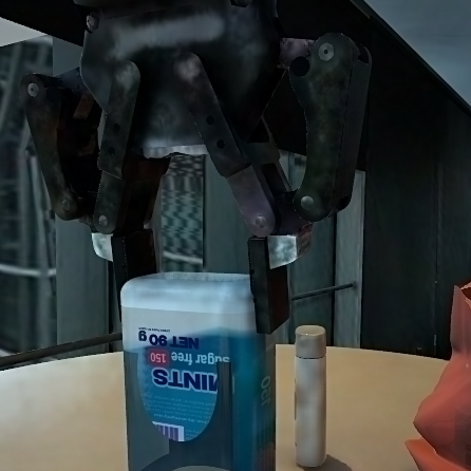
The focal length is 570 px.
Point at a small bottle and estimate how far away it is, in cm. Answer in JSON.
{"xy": [311, 456], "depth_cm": 49.8}
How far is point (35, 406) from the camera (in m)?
0.676
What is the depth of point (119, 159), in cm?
21.6
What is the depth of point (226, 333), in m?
0.211
